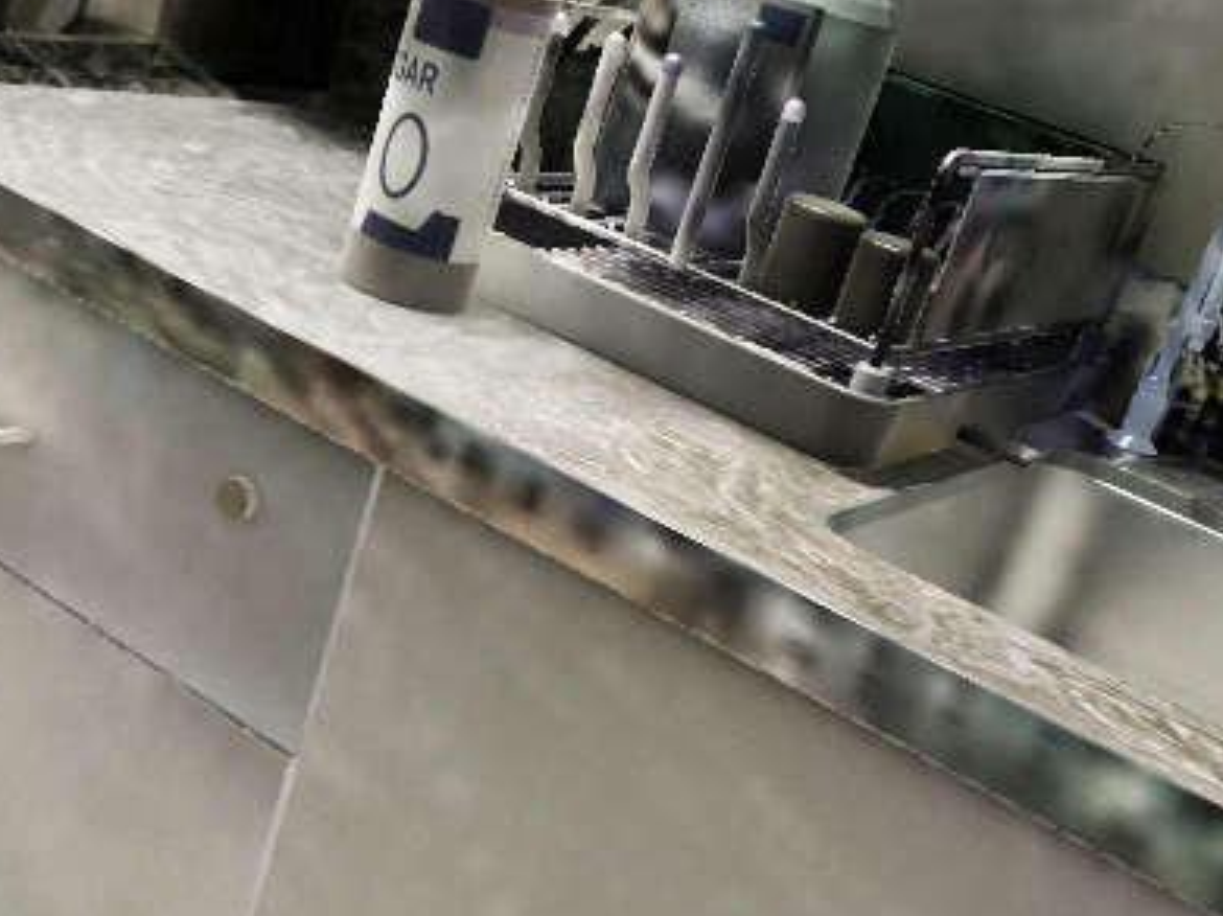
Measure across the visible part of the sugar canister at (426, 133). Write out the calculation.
True size ≈ 7.4 cm
Opposite edges: (379, 119), (513, 159)
Apparent size = √((513 - 379)² + (159 - 119)²) = 140 px
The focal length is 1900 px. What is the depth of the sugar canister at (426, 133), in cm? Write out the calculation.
Distance from the camera = focal length · true size / apparent size = 1900 · 7.4 / 140 = 100.4 cm
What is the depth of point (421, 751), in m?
0.93
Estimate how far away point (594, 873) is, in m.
0.88
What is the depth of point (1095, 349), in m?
1.28
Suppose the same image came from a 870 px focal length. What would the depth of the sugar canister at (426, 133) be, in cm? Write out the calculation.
Distance from the camera = focal length · true size / apparent size = 870 · 7.4 / 140 = 46.0 cm
